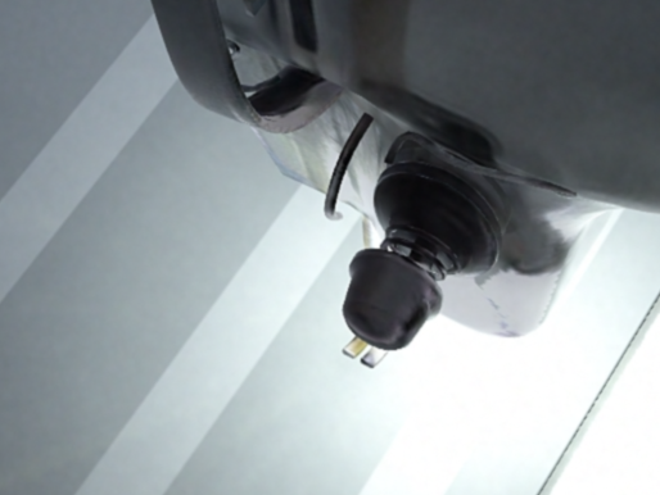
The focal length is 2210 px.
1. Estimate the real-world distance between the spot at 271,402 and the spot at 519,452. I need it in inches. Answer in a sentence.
In the real scene, the spot at 271,402 and the spot at 519,452 are separated by 2.2 inches, point to point.
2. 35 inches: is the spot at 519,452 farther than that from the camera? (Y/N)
N
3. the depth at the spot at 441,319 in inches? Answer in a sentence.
The spot at 441,319 is at a depth of 20.0 inches.
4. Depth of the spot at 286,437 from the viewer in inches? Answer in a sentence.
From where the picture was taken, the spot at 286,437 is about 19.3 inches away.
